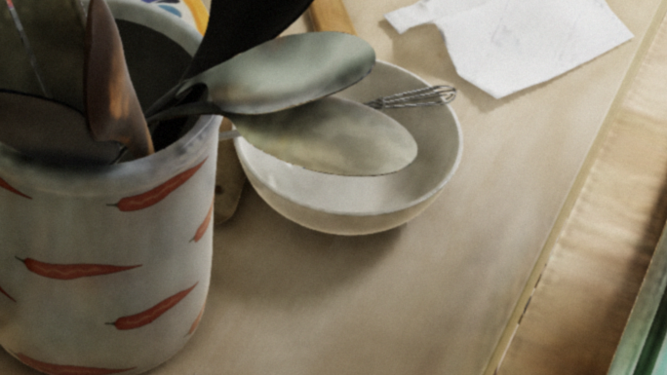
sensor-to-large metal spoon @ [297, 59] distance:
79.5 centimeters.
the serving spoon @ [319, 137] depth from viewpoint:
75.2 centimeters.
the crumpled tissue @ [517, 39] → the serving spoon @ [319, 137] length:
42.6 centimeters.
measured depth of the crumpled tissue @ [517, 39]:
114.7 centimeters.
measured depth of the white utensil crock @ [38, 242]:
83.6 centimeters.
distance from camera to the point at [385, 188]:
103.9 centimeters.
